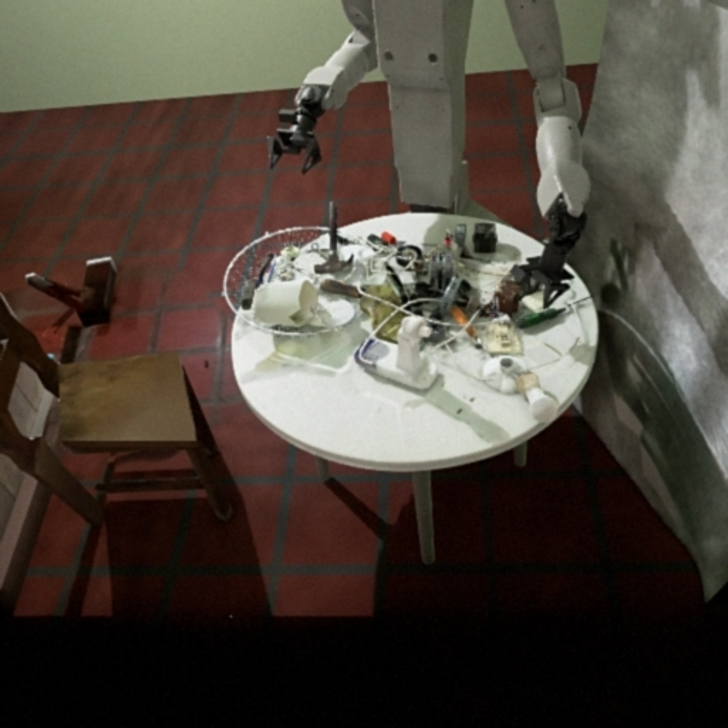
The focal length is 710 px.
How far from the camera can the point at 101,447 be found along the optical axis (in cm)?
207.3

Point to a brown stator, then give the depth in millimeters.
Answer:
[504, 292], 1813 millimeters

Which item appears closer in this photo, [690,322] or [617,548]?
[690,322]

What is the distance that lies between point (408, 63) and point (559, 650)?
5.335ft

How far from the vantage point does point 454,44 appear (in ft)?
6.190

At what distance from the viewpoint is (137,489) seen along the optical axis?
223.4 centimetres

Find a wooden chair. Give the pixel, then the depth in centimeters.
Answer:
(117,421), 206.9 centimeters

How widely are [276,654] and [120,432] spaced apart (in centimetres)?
77.2

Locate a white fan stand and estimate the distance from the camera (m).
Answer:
(397, 366), 1.708 m

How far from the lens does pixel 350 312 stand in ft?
6.011

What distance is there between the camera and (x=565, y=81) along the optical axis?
178.5 centimetres

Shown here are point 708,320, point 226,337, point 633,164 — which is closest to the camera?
point 708,320

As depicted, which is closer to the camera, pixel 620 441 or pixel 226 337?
pixel 620 441

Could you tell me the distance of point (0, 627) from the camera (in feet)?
7.115

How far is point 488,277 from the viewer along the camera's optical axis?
196.8 cm

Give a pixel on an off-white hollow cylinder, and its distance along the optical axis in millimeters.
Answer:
(295,300), 1782 millimeters

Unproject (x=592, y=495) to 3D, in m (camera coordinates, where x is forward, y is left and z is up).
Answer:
(2.261, -0.725, -0.418)

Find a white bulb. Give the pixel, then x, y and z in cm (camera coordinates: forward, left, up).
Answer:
(529, 383), at (162.7, -37.8, -4.4)

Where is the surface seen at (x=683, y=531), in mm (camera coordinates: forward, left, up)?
(2089, -937, -490)

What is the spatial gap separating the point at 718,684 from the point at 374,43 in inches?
79.68

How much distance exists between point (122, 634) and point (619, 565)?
58.26 inches

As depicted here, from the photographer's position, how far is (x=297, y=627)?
2.068 metres
